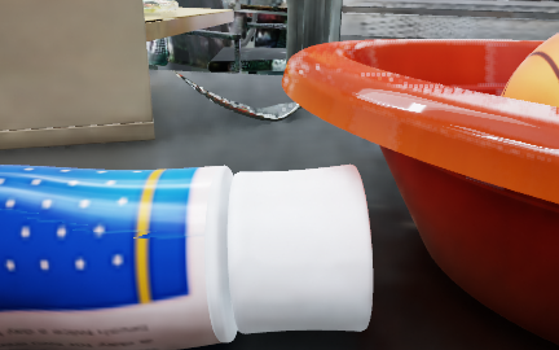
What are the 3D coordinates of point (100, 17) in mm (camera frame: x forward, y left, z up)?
(183, 73, 64)

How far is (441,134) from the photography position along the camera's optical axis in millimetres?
54

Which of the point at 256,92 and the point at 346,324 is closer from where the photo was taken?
the point at 346,324

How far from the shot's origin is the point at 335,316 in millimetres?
74

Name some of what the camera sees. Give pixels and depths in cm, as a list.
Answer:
- silver utensil [273, 114]: 25.4 cm

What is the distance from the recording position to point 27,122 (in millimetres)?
189

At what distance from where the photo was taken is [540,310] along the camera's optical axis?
0.085 metres

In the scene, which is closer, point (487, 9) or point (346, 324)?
point (346, 324)

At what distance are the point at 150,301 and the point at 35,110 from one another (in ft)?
0.493

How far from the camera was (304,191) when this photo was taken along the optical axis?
7.6 centimetres

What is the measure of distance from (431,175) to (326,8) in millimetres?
366

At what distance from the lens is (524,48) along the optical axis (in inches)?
6.70

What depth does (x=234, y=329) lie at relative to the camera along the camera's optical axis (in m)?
0.081

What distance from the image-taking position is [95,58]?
18.8 centimetres

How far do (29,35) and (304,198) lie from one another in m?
0.157

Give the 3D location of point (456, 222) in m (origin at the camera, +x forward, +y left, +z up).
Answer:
(0.088, -0.035, -0.009)
